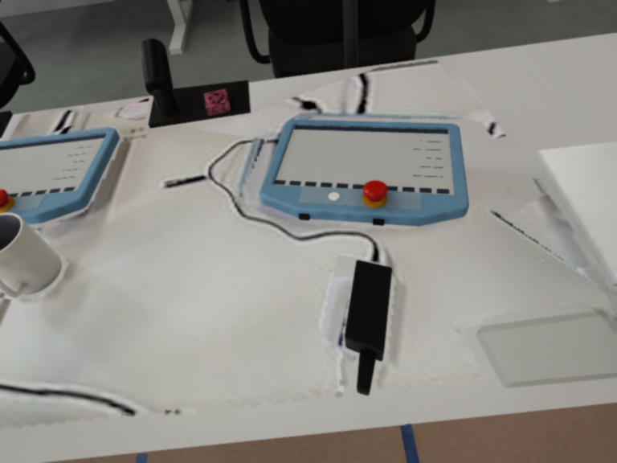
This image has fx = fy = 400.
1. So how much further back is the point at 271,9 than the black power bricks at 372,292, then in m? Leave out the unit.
0.547
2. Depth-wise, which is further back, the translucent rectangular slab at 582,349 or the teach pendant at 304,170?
teach pendant
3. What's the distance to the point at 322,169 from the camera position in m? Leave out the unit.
0.627
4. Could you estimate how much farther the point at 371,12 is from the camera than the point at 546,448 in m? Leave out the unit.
0.738
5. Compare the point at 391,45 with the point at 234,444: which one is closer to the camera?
point at 234,444
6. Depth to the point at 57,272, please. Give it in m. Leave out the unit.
0.591
